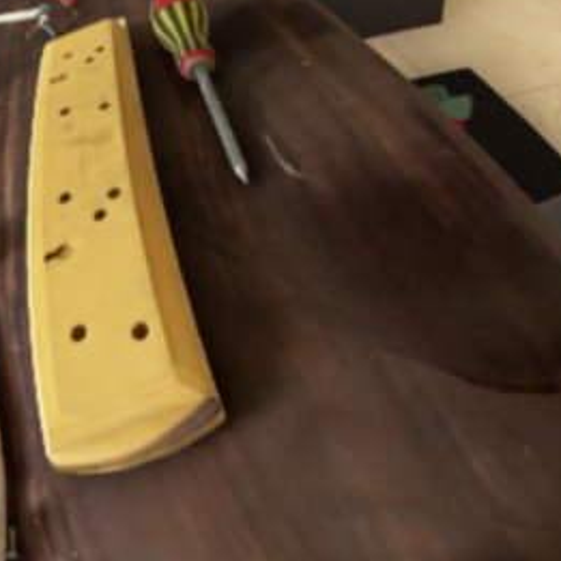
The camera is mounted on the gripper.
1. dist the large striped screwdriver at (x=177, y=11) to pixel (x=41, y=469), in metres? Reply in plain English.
Just about 0.255 m.
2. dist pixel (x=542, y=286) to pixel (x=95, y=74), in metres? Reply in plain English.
Just about 0.248 m.
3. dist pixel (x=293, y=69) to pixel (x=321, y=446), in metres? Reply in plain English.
Just about 0.210 m.
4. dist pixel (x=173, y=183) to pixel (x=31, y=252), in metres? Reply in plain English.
Just about 0.076 m.
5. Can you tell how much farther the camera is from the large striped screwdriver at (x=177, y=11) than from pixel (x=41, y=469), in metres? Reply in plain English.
Around 0.105 m, I think.
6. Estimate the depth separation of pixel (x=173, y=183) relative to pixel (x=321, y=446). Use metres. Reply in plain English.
Pixel (x=173, y=183) sits 0.072 m further back.
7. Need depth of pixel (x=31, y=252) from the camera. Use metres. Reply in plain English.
Maybe 0.177 m.
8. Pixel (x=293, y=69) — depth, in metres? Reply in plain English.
I'd estimate 0.266 m.
